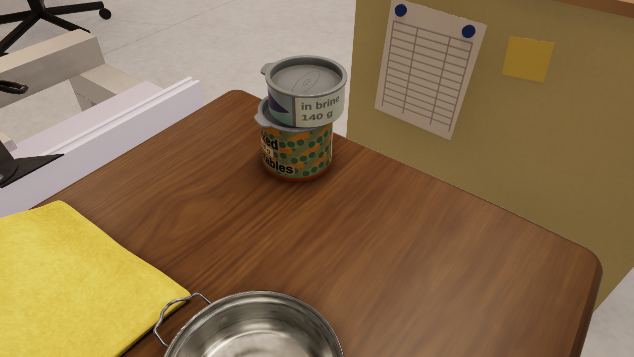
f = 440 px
**please estimate depth for point (371, 243)
(Unit: mm) Reply in plain English.**
That's 331mm.

**Quick one: depth of point (217, 169)? (Unit: mm) Reply in plain English.**
I'd say 391mm.

**Could you estimate how much farther point (514, 66) is from the camera than point (588, 294)? (Unit: mm) Reply in plain English.**
Around 512mm, I think.

